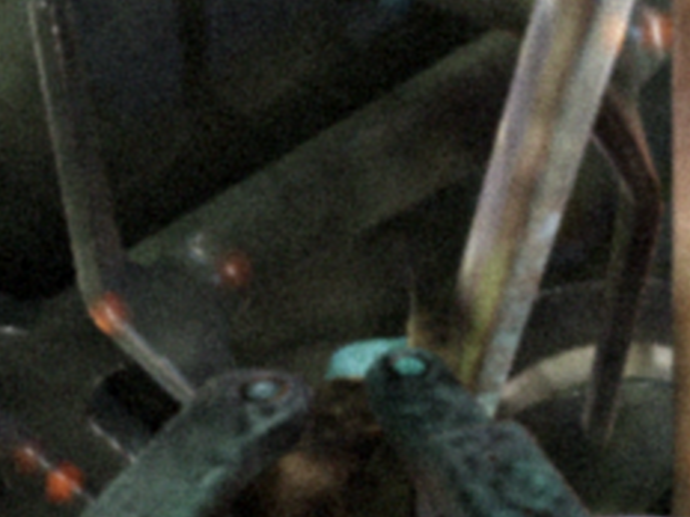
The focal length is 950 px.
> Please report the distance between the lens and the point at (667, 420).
~23.3 cm
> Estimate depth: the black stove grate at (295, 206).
~20.5 cm
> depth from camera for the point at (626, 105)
~16.2 cm
